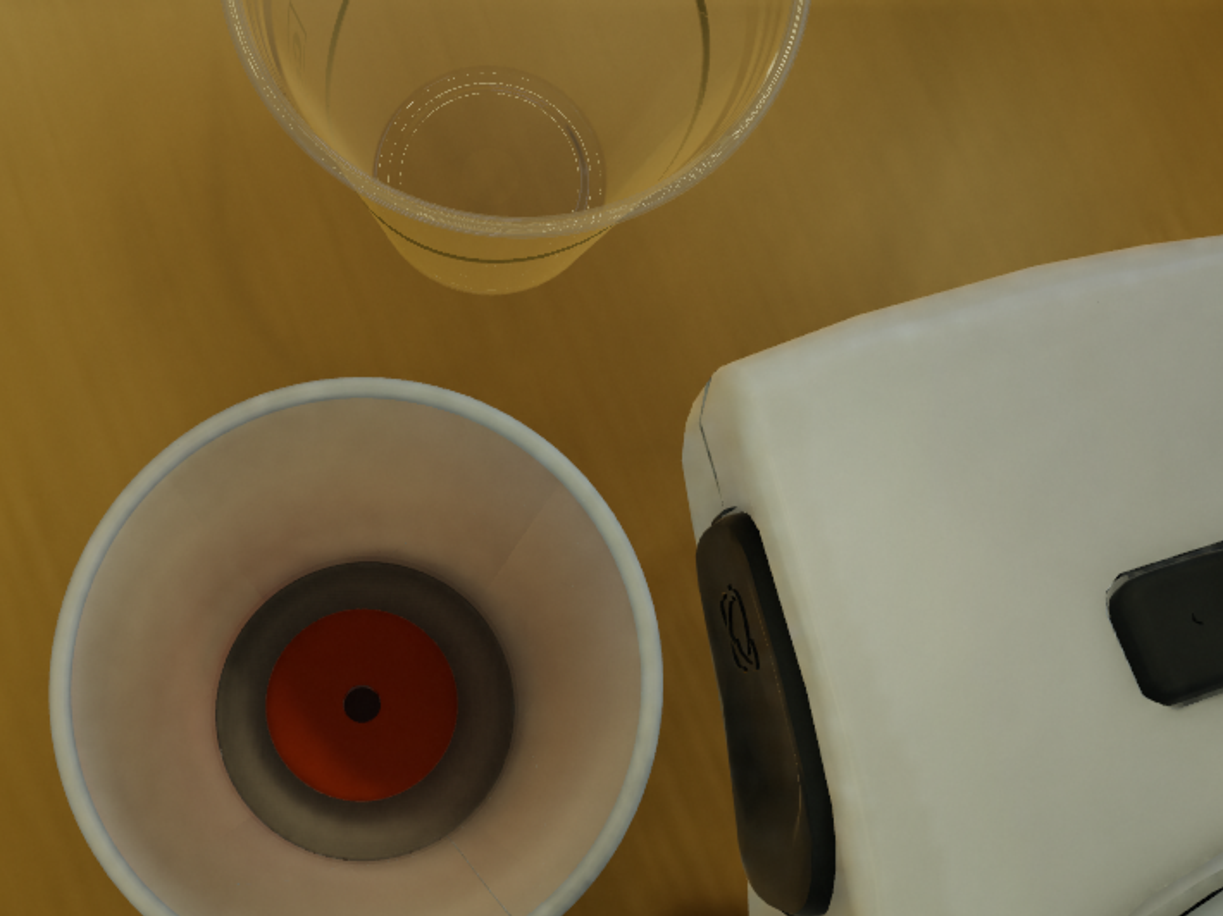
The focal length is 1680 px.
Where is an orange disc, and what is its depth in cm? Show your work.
Location: (414, 679)
Edge pixels: (265, 705), (458, 705)
Size in the image = 458 - 265 = 193 px
Actual size ≈ 3.8 cm
Depth = focal length * actual size / size in the image = 1680 * 3.8 / 193 = 33.1 cm
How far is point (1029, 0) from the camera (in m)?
0.386
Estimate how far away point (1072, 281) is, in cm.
12.9
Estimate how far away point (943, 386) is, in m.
0.124
